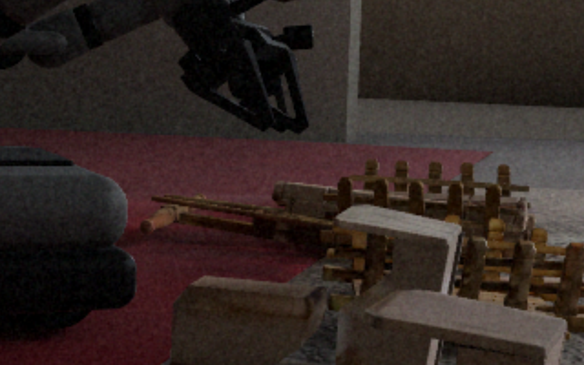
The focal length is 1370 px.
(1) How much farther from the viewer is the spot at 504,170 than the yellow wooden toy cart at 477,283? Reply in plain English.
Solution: The spot at 504,170 sits 0.77 meters further back.
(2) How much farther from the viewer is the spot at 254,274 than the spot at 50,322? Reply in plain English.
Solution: The spot at 254,274 sits 0.43 meters further back.
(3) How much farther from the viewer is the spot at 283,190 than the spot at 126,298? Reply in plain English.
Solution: The spot at 283,190 sits 0.71 meters further back.
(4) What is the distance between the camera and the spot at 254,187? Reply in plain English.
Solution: 3.33 meters from the camera.
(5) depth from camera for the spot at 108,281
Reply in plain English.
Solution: 1.57 meters.
